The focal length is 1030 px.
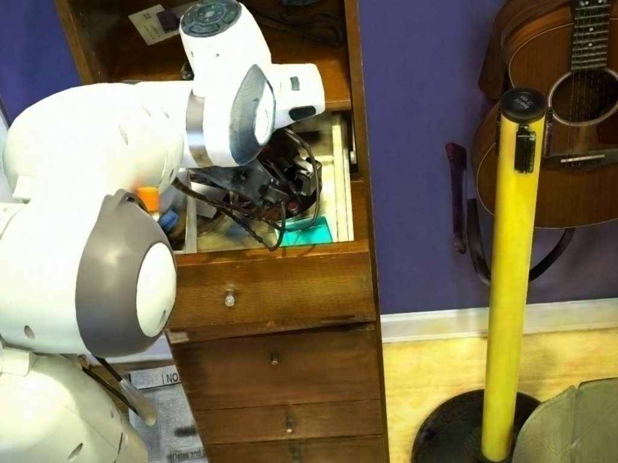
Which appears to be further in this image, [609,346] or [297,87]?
[609,346]

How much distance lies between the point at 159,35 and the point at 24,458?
89.3cm

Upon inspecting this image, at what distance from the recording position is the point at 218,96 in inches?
42.00

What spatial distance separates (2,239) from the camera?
2.364ft

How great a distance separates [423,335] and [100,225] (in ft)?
5.846

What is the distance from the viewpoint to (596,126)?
1.723m

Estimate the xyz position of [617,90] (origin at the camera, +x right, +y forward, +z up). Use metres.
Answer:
(0.531, 1.765, 0.243)

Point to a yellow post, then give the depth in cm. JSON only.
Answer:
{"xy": [497, 422], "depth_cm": 203.2}

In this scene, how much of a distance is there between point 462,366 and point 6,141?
1.747 meters

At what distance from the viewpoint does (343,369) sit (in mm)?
1813

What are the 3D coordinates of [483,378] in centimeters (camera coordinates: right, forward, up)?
(40.1, 235.5, -33.7)

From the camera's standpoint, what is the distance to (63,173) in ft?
2.497

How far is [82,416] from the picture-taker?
2.484ft

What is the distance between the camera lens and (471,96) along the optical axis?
1892mm

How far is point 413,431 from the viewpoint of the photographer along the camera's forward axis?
228.0 cm

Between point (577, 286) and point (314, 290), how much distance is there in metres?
1.218

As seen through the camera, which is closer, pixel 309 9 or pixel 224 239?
pixel 224 239

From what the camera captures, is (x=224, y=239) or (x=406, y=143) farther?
(x=406, y=143)
